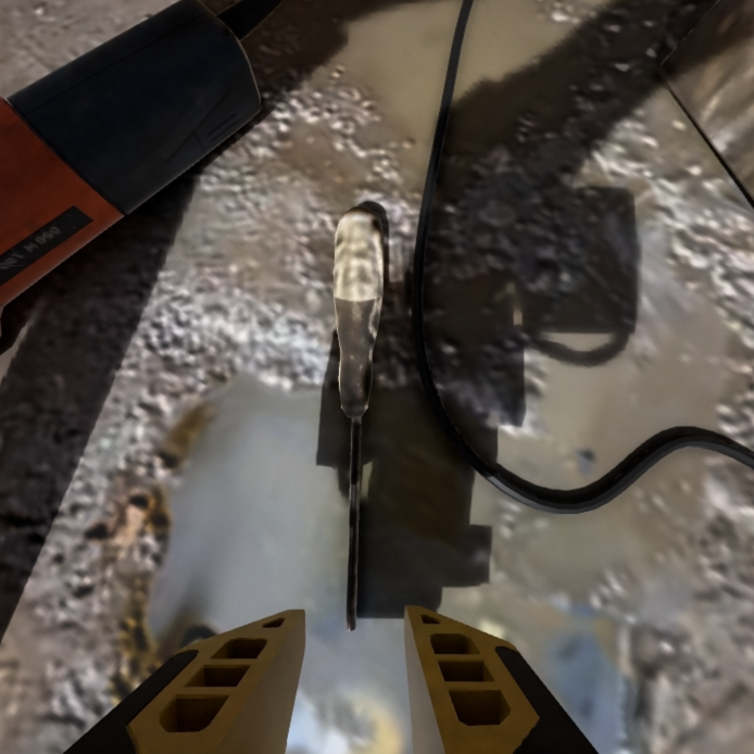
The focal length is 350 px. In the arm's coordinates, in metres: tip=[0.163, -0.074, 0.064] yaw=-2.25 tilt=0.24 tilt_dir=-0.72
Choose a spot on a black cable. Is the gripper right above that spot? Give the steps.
Black cable: at (461, 444)
Going straight down, the gripper lands at: (363, 555)
Error right in the image ≈ 0.048 m
Error up in the image ≈ 0.053 m
Image right, in the arm's axes = (cos(yaw), sin(yaw)) = (cos(-2.25), sin(-2.25)) = (-0.628, -0.778)
Image up, in the arm's axes = (-sin(yaw), cos(yaw)) = (0.778, -0.628)
Move = error right × image right + error up × image up = 0.048 × (-0.628, -0.778) + 0.053 × (0.778, -0.628) = (0.011, -0.071) m
Target = tip + move = (0.163, -0.074) + (0.011, -0.071) = (0.174, -0.145) m
Length of the move = √(0.011² + (-0.071)²) = 0.072 m
Lined up (within 0.02 m)? 0.072 ≥ 0.02, so no
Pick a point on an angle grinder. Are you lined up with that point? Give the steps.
Angle grinder: at (150, 108)
Going straight down, the gripper lands at: (363, 555)
Error right in the image ≈ -0.100 m
Error up in the image ≈ 0.208 m
Image right, in the arm's axes = (cos(yaw), sin(yaw)) = (cos(-2.25), sin(-2.25)) = (-0.628, -0.778)
Image up, in the arm's axes = (-sin(yaw), cos(yaw)) = (0.778, -0.628)
Move = error right × image right + error up × image up = -0.100 × (-0.628, -0.778) + 0.208 × (0.778, -0.628) = (0.225, -0.053) m
Target = tip + move = (0.163, -0.074) + (0.225, -0.053) = (0.388, -0.127) m
Length of the move = √(0.225² + (-0.053)²) = 0.231 m
Lined up (within 0.02 m)? 0.231 ≥ 0.02, so no
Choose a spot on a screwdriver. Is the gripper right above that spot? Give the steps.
Screwdriver: at (357, 338)
Going straight down, the gripper lands at: (363, 555)
Error right in the image ≈ -0.004 m
Error up in the image ≈ 0.105 m
Image right, in the arm's axes = (cos(yaw), sin(yaw)) = (cos(-2.25), sin(-2.25)) = (-0.628, -0.778)
Image up, in the arm's axes = (-sin(yaw), cos(yaw)) = (0.778, -0.628)
Move = error right × image right + error up × image up = -0.004 × (-0.628, -0.778) + 0.105 × (0.778, -0.628) = (0.084, -0.063) m
Target = tip + move = (0.163, -0.074) + (0.084, -0.063) = (0.247, -0.137) m
Length of the move = √(0.084² + (-0.063)²) = 0.105 m
Lined up (within 0.02 m)? 0.105 ≥ 0.02, so no
